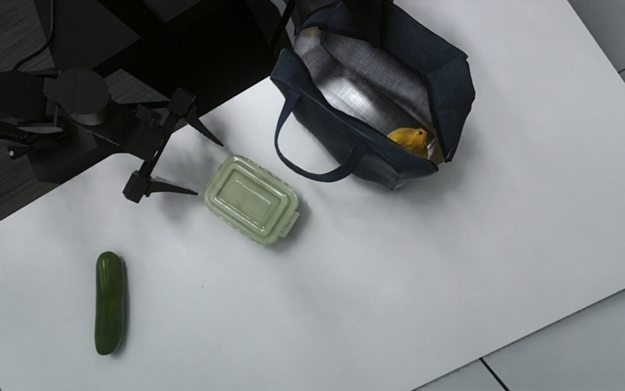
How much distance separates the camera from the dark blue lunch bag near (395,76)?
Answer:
I'd estimate 46 centimetres.
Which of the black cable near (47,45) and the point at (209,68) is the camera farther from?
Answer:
The point at (209,68) is deeper.
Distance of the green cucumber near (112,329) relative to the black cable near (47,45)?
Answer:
About 55 centimetres apart.
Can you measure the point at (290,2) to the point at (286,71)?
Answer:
Close to 46 centimetres.
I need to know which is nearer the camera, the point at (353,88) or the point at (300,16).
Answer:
The point at (353,88), it seems.
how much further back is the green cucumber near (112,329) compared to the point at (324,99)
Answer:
The green cucumber near (112,329) is farther by 13 centimetres.
